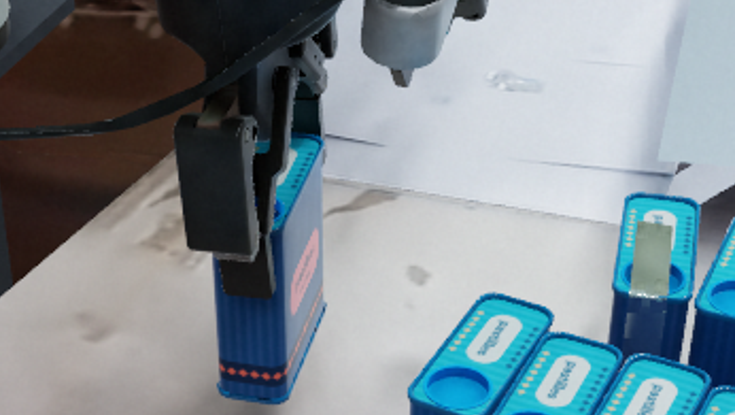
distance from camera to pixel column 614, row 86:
42.0 in
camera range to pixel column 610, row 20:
44.9 in
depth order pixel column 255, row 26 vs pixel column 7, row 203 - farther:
Pixel column 7, row 203
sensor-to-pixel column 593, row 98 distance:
41.4 in
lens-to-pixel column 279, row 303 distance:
28.3 in
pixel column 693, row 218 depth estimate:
30.7 in
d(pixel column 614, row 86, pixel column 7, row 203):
38.6 in
